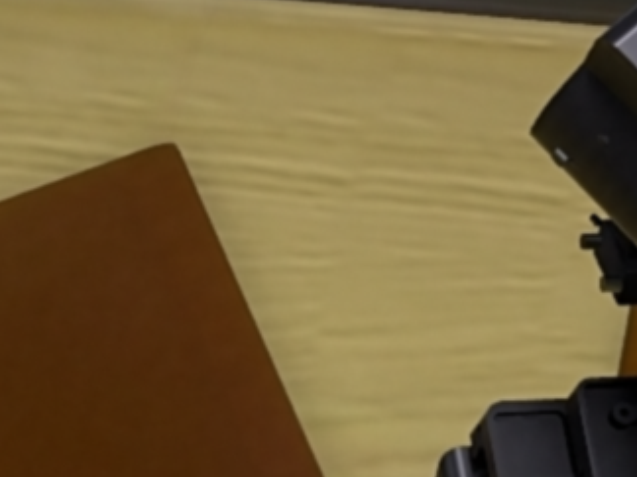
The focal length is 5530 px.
How far off is the point at 366,52 from whoever took this picture? 167 cm
How far is it from the point at 455,50 over to the point at 575,32? 4 cm
Judging from the image, how far is the point at 120,108 from the point at 248,328? 10 cm
How far from the point at 590,209 is the point at 366,52? 9 cm
Let me know the depth of the point at 575,32. 166 cm
distance camera the point at 120,108 167 cm
Where along the depth axis is the point at 590,209, counting from the camera? 162 cm
